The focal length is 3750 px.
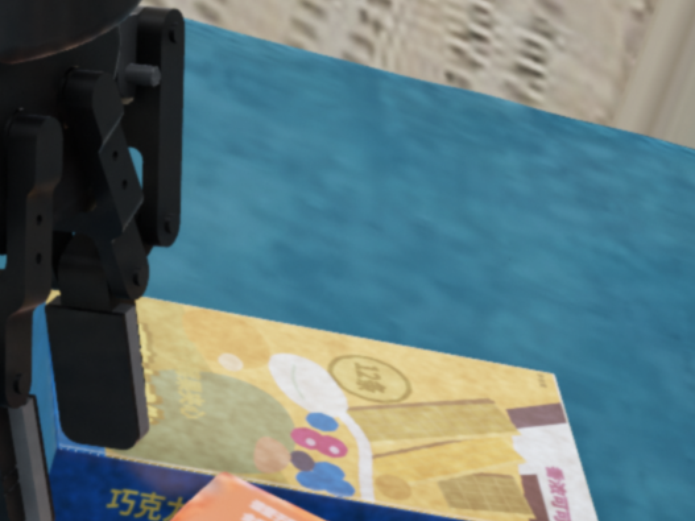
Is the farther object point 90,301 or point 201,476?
point 201,476

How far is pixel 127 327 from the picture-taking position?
91.9 cm

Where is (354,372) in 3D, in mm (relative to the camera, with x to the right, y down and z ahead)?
(2, 31, 1053)

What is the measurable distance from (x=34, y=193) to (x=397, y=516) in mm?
183

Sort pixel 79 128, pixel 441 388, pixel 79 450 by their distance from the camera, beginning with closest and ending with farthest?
1. pixel 79 128
2. pixel 79 450
3. pixel 441 388

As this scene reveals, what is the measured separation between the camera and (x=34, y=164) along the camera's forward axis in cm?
85.4

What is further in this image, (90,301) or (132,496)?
(132,496)

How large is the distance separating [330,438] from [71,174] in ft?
0.524

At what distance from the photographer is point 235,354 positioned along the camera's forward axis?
1043 millimetres

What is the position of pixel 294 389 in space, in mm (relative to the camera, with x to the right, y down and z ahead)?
(-15, 36, 1035)

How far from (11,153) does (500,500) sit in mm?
216

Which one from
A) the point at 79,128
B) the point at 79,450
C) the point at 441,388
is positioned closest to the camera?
the point at 79,128

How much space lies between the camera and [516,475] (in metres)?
1.028

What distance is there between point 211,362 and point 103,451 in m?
0.066

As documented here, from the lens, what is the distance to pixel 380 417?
1035 millimetres

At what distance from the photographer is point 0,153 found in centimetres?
85.6

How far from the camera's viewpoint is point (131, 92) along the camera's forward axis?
92.2 cm

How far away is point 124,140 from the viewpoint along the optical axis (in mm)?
896

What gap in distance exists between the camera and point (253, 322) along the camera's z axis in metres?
1.061

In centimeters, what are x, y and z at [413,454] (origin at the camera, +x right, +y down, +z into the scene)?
(1.8, 5.3, 102.3)

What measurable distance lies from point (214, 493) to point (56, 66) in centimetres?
12.5

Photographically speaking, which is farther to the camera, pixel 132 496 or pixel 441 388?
pixel 441 388

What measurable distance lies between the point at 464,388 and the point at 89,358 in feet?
0.551
